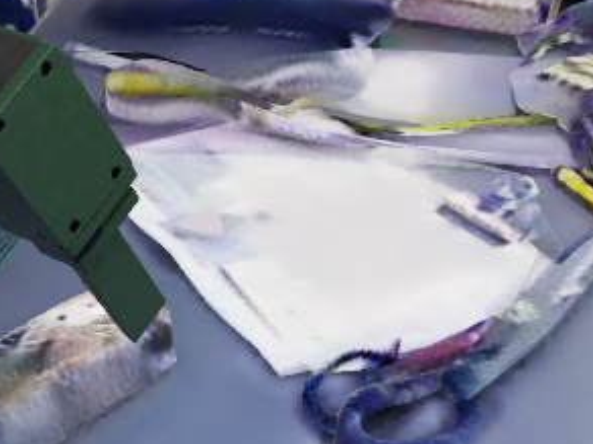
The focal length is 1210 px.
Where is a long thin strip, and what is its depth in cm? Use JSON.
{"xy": [248, 86], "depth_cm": 93.4}
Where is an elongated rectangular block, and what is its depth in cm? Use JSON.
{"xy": [514, 15], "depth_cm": 102.8}
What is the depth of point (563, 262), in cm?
71.0
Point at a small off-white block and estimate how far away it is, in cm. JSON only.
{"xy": [35, 406], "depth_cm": 55.8}
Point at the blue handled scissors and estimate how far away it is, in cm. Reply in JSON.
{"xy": [520, 329], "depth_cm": 64.4}
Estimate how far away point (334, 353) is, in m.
0.643
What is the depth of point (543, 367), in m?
0.644
